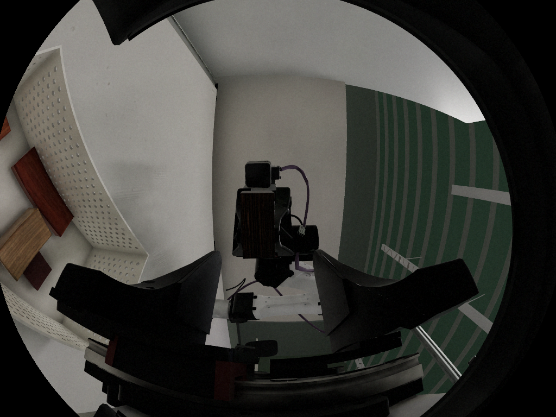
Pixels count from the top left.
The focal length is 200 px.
Question: What's the depth of the dark brown wood block near (260, 233) in this frame, in m? Round it. Reply in plain English.
Answer: It's roughly 0.17 m from the lens.

Question: From the camera's viewpoint, is point (333, 290) closer in than point (253, 301)? (Y/N)
Answer: Y.

Question: Which is the far one, the long red brown wood block near (62, 219) or point (145, 107)? Reply in plain English.
Answer: Probably point (145, 107).

Question: closest to cam between point (108, 181) and point (81, 157)? Reply in plain English.
Answer: That would be point (81, 157).

Question: Checking: how far is point (138, 384) from my camera right now, in m? Round it. Reply in plain English.
Answer: I'd estimate 0.02 m.

